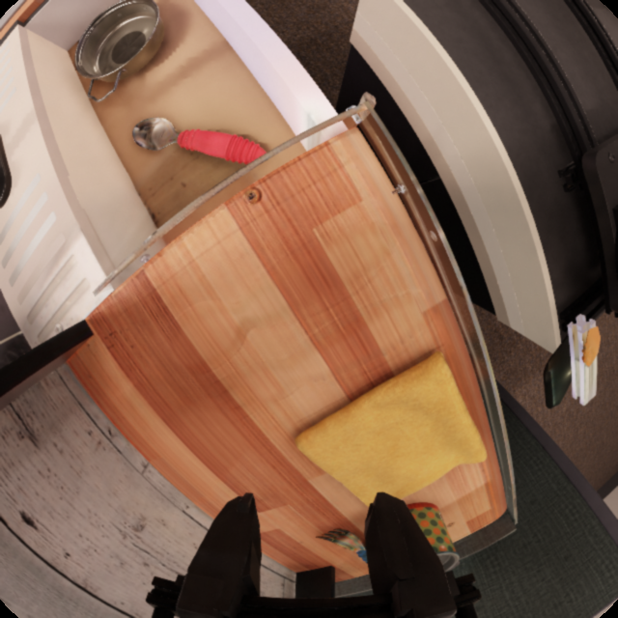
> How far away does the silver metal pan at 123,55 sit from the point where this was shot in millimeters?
about 172 millimetres
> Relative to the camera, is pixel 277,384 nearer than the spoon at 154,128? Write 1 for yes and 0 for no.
1
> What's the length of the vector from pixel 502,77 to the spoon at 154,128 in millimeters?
about 301 millimetres
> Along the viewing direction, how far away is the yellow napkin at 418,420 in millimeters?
about 159 millimetres
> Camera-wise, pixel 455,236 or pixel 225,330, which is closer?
pixel 225,330
